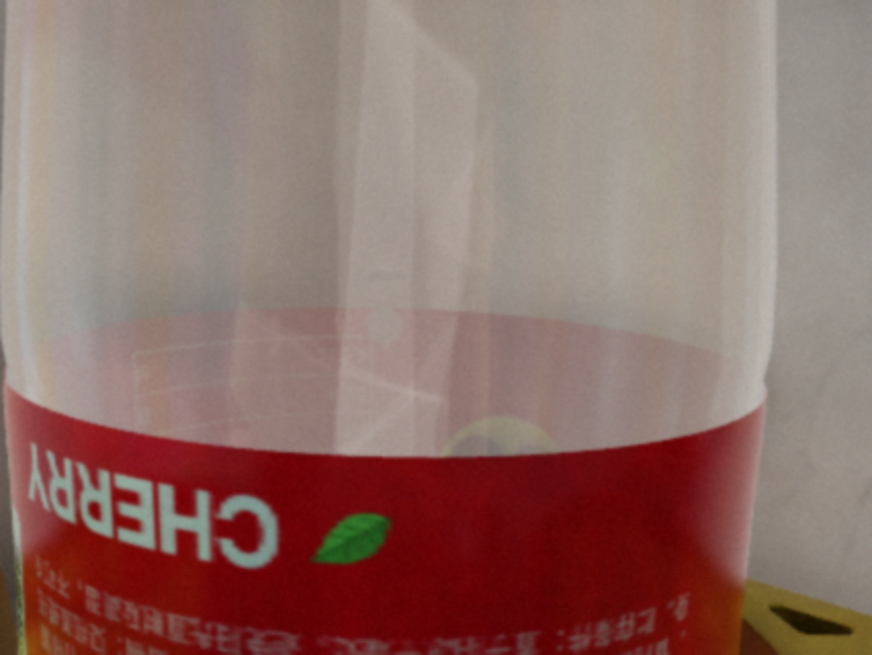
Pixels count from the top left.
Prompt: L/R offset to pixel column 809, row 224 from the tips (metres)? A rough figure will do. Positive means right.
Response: 0.06

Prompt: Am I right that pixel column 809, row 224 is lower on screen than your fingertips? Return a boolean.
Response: false

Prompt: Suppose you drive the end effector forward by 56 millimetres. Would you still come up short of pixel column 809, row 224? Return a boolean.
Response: false

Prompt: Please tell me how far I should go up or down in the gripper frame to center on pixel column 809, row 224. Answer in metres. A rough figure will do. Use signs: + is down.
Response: -0.03

